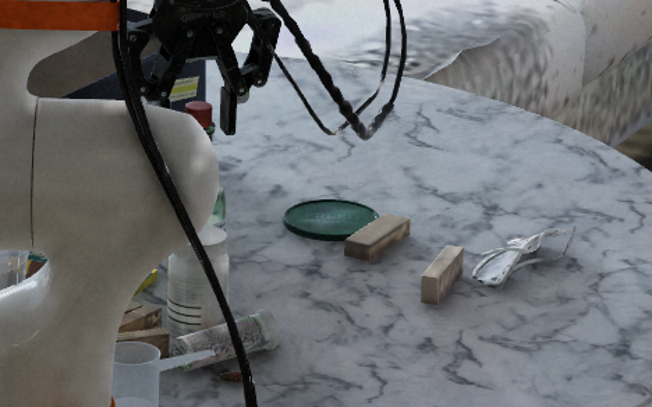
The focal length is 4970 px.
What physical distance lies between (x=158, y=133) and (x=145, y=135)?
0.019 metres

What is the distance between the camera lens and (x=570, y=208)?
4.426 metres

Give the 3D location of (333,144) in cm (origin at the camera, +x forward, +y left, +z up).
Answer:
(455.7, -0.7, 5.4)

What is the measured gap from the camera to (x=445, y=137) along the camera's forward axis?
4582mm

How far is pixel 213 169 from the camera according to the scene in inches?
137.65

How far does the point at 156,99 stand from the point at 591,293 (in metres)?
0.424

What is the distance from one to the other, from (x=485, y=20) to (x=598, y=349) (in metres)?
1.908

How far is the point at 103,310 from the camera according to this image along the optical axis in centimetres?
350.6

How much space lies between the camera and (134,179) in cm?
346.2

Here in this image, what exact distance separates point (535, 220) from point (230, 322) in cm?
96.7

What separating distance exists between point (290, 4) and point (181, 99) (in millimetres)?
1516

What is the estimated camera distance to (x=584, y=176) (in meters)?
4.499

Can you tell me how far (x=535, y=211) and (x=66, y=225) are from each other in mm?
1016

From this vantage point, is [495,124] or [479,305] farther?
[495,124]

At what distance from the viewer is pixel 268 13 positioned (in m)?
4.123

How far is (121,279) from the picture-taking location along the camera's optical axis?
11.473 ft

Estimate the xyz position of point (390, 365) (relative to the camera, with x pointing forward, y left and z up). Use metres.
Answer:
(4.090, -0.053, -0.134)

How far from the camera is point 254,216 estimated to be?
4387 mm

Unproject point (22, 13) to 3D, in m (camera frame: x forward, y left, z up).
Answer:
(3.451, 0.211, 0.132)
